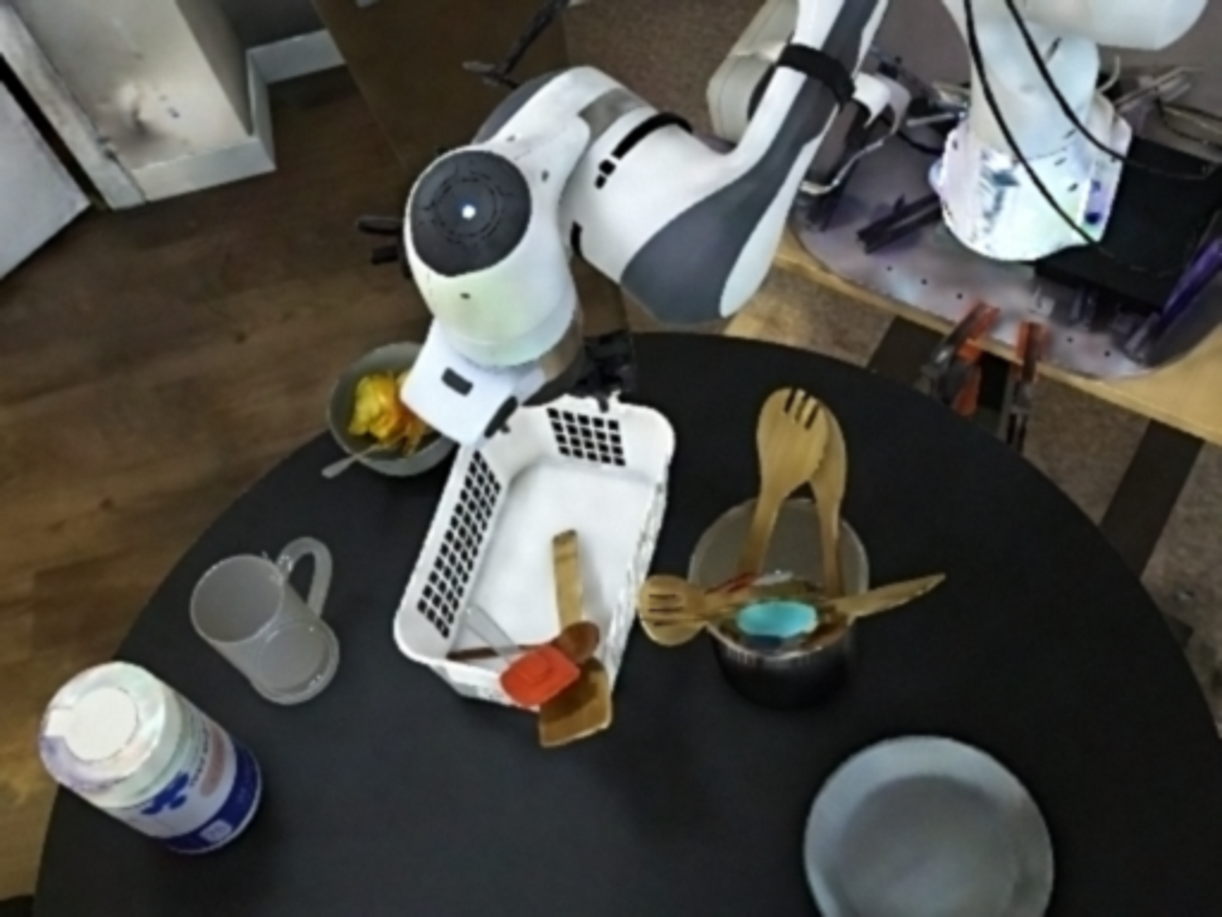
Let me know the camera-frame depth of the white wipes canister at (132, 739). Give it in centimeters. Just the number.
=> 113.6
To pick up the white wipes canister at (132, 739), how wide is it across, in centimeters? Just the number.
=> 10.8
